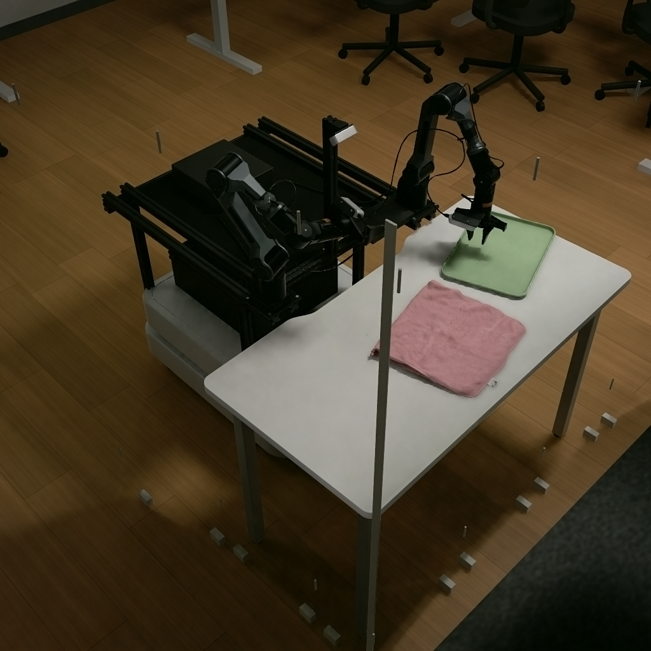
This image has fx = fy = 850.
- distance from camera to the pink towel at (447, 346): 2.33 m
- depth to the spot at pixel (554, 597): 2.61 m
- the spot at pixel (131, 320) vs the spot at pixel (248, 363) farther: the spot at pixel (131, 320)
- more distant: the spot at pixel (406, 637) or the spot at pixel (97, 341): the spot at pixel (97, 341)
- distant one of the spot at pixel (502, 465), the spot at pixel (529, 375): the spot at pixel (502, 465)
- line length the spot at pixel (554, 597) to the pink towel at (447, 346): 0.90 m
